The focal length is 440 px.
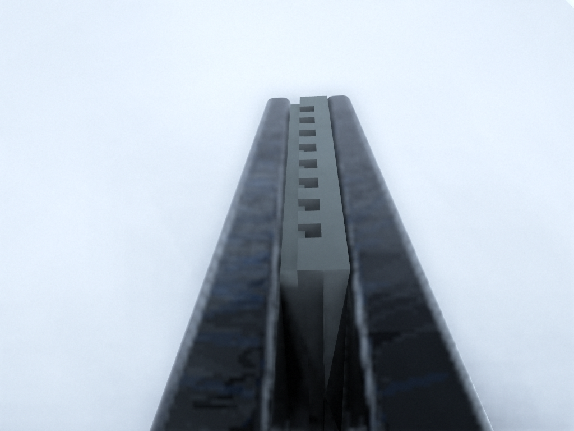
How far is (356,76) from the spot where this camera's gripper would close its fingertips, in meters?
0.024

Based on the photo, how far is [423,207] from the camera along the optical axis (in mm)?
77

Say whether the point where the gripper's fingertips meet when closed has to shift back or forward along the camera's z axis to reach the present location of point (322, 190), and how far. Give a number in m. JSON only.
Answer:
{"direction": "back", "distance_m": 0.029}

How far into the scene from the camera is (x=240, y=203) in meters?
0.041

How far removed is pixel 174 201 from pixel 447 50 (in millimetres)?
59

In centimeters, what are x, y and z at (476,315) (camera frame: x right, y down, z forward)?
(3.1, 1.6, 7.2)

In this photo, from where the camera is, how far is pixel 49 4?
9.1 cm

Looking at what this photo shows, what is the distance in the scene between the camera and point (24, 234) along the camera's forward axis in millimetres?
79

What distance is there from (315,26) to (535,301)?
0.064 meters

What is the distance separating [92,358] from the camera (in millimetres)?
73

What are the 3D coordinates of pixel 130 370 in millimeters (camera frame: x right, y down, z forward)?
(-26, 25, 72)

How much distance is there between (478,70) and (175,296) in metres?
0.069

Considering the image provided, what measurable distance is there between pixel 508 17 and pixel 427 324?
0.260 ft

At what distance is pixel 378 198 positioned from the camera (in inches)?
1.62

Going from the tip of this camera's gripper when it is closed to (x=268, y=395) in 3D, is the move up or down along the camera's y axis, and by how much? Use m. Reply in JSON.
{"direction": "down", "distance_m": 0.018}

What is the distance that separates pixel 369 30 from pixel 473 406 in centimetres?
7.7

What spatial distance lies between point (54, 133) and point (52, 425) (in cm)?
5.1

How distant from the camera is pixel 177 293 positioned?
0.075 metres

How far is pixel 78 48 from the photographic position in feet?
0.288

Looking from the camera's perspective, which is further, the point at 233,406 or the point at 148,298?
the point at 148,298

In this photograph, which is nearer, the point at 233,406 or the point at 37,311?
the point at 233,406

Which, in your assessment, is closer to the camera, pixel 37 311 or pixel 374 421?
pixel 374 421

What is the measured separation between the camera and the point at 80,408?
0.234 feet

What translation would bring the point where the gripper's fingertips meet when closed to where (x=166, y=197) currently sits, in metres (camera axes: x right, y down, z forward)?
(-0.025, 0.004, 0.008)

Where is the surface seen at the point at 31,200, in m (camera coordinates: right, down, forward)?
(-0.047, -0.003, 0.080)
